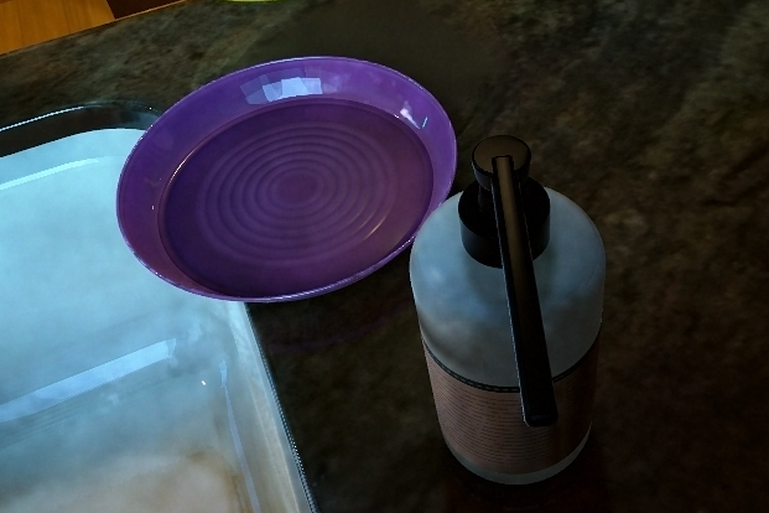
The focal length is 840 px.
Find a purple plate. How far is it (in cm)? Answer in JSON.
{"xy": [289, 222], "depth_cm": 45.0}
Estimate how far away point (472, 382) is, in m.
0.287
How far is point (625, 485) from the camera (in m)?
0.350
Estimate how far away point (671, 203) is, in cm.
44.7
